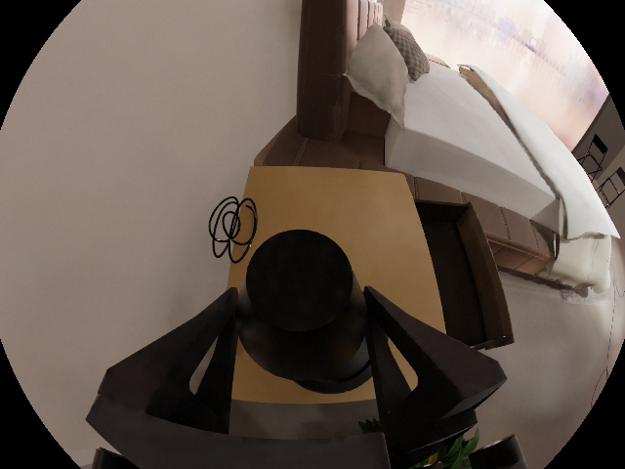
Query: camera to the spot at <533, 148> distance pls
Result: ~70.1 cm
Query: How much distance lies between the spot at <440, 240> and the pillow at <377, 82>, point to point?
Result: ~55.5 cm
Query: Which one is farther, camera-wise: the lamp at <294, 327> or the white blanket at <528, 122>?
Result: the white blanket
Query: closer one? the spot at <265, 261> / the spot at <440, 240>
Result: the spot at <265, 261>
Query: Is it the case that the spot at <218, 352> is closer to the camera than the spot at <463, 244>?
Result: yes
Query: camera to the spot at <460, 217> distance pls
Result: ~64.3 cm
